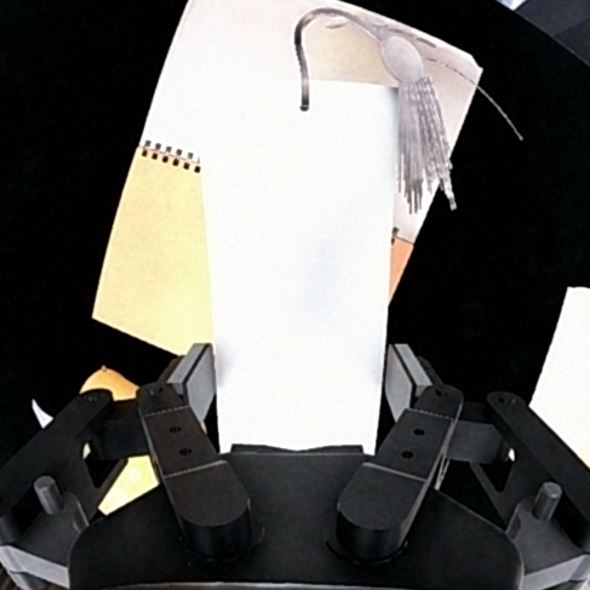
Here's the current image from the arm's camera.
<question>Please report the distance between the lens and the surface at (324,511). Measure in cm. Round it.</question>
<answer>~6 cm</answer>
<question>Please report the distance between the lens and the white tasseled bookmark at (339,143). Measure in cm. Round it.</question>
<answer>~13 cm</answer>
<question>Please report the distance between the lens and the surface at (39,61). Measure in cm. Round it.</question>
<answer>~24 cm</answer>
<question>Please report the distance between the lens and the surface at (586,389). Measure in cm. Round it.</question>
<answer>~30 cm</answer>
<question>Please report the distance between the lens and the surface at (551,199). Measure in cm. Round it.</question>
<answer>~26 cm</answer>
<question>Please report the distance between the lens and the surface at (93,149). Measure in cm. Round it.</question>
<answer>~26 cm</answer>
